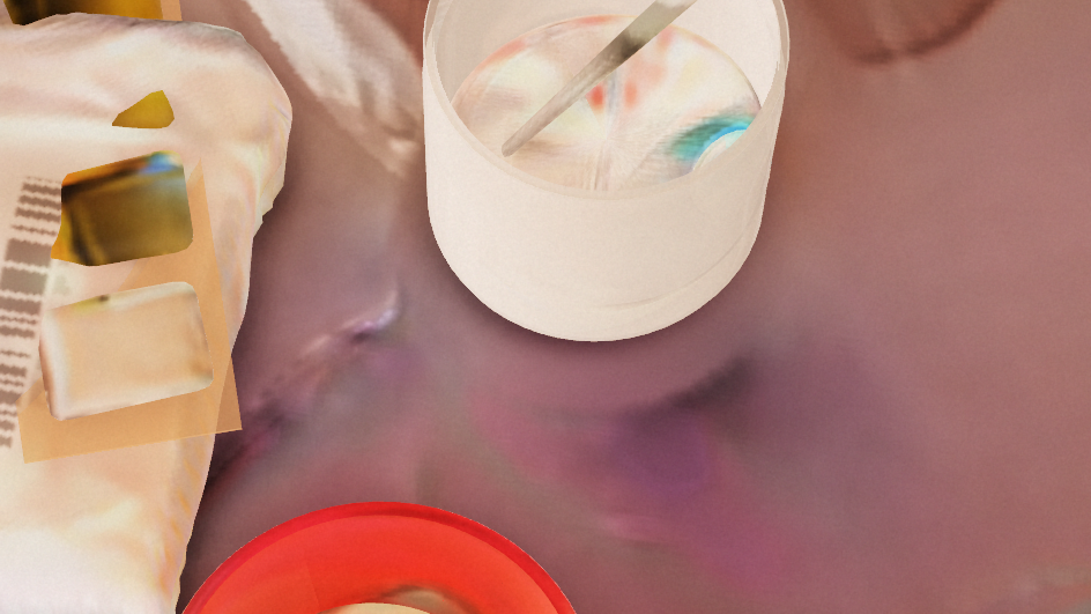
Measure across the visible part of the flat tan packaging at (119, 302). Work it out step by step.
Real span ≈ 4.5 cm
Opposite edges: (44, 314), (220, 287)
Span in the image = √((220 - 44)² + (314 - 287)²) = 178 px
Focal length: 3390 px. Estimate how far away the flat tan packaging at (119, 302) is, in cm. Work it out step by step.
Distance from the camera = focal length · real span / span in the image = 3390 · 4.5 / 178 = 85.7 cm
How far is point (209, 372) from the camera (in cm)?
85.0
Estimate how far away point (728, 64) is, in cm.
89.8
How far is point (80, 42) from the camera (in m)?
0.892
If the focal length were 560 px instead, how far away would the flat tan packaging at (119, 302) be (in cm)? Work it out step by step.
Distance from the camera = focal length · real span / span in the image = 560 · 4.5 / 178 = 14.2 cm
